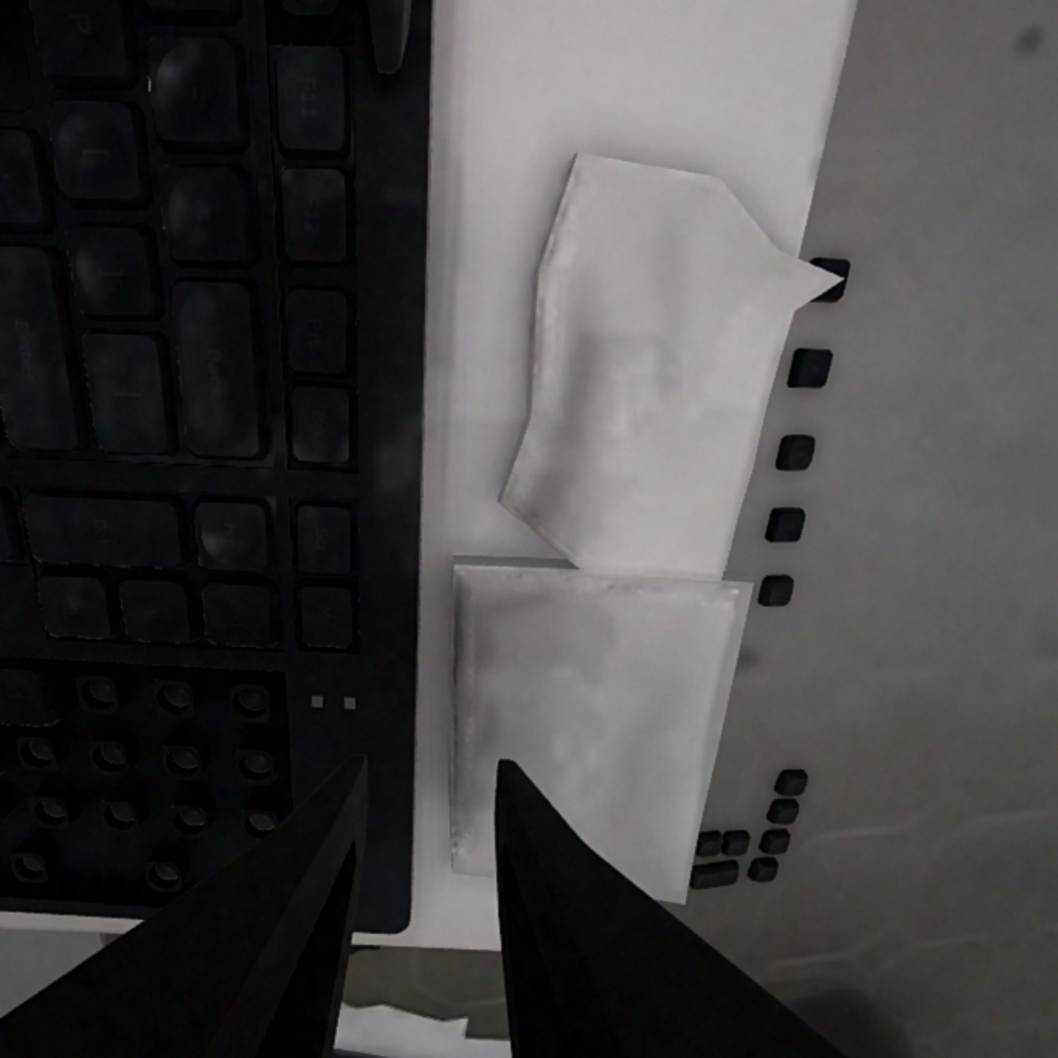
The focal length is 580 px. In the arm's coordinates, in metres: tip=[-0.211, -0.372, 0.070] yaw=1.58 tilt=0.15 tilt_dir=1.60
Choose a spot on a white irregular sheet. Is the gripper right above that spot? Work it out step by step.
White irregular sheet: at (653, 295)
Where the gripper would land: (416, 690)
Error right in the picture ≈ 0.047 m
Error up in the picture ≈ 0.088 m
Picture right, in the arm's axes = (cos(yaw), sin(yaw)) = (cos(1.58), sin(1.58)) = (-0.009, 1.000)
Picture up, in the arm's axes = (-sin(yaw), cos(yaw)) = (-1.000, -0.009)
Move = error right × picture right + error up × picture up = 0.047 × (-0.009, 1.000) + 0.088 × (-1.000, -0.009) = (-0.088, 0.046) m
New position = tip + move = (-0.211, -0.372) + (-0.088, 0.046) = (-0.299, -0.326) m
Distance to move = √((-0.088)² + 0.046²) = 0.099 m
Lined up (within 0.02 m)? 0.099 ≥ 0.02, so no
